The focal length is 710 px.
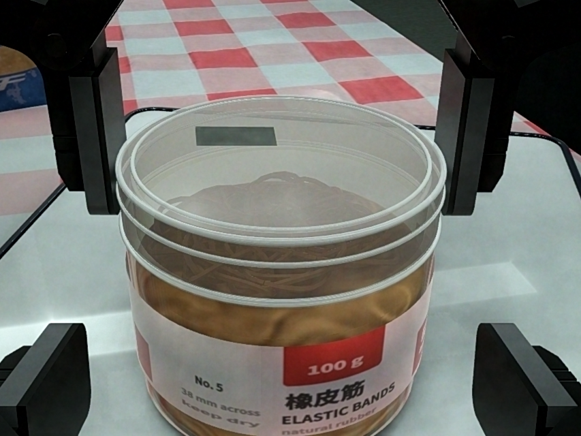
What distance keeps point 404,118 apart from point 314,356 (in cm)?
25.4

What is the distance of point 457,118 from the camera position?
165 millimetres

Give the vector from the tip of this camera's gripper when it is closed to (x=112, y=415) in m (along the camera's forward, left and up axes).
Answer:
(0.033, 0.047, -0.024)

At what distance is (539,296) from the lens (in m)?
0.244

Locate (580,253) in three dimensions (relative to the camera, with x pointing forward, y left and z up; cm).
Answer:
(26.8, -10.9, -1.3)

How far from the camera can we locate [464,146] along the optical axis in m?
0.167

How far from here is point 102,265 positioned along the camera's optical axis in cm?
25.8

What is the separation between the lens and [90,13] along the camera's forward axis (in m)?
0.148

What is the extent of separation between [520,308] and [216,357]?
0.121m

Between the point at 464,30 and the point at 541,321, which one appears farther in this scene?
the point at 541,321

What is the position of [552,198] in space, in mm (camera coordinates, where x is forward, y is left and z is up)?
(304, -112, 8)

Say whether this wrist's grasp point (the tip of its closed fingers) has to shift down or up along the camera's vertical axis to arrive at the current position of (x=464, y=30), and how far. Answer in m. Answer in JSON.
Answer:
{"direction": "up", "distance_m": 0.070}

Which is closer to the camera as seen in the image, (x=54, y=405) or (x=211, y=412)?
(x=54, y=405)

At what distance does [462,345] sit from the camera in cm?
22.2

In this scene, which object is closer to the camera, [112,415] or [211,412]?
[211,412]

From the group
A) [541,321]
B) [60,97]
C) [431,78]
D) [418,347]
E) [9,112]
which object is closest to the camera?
[60,97]

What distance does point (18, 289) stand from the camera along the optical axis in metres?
0.245

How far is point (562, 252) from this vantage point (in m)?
0.268

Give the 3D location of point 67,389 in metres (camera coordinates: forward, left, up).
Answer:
(0.141, 0.044, -0.034)

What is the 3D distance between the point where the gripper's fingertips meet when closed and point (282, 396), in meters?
0.011

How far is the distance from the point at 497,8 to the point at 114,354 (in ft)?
0.479

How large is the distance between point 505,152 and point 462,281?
0.088 meters

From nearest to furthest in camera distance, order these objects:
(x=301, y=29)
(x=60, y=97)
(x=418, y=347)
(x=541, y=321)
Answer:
(x=60, y=97) → (x=418, y=347) → (x=541, y=321) → (x=301, y=29)

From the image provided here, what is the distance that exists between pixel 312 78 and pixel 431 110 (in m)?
0.086

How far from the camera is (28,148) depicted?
35.7 cm

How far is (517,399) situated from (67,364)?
3.40 inches

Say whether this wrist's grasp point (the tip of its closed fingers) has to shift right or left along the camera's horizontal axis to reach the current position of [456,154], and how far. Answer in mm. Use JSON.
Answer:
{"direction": "right", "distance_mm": 41}
